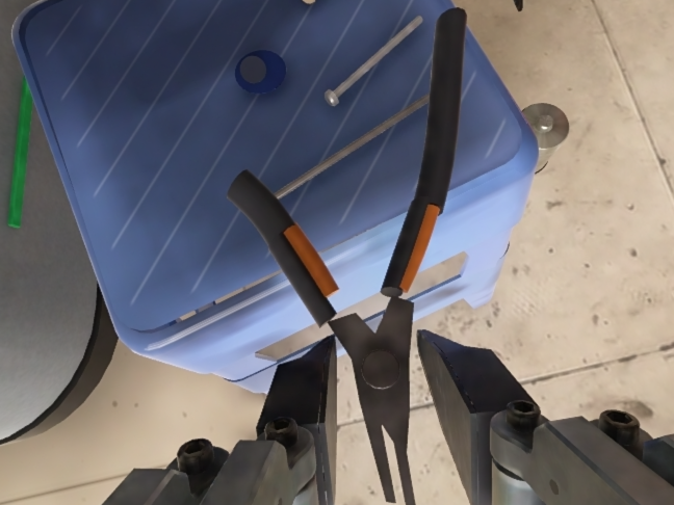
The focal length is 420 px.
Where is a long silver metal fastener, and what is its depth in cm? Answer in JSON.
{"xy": [406, 31], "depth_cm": 21.4}
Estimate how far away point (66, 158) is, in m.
0.220
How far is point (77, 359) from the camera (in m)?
0.469
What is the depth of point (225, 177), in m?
0.214
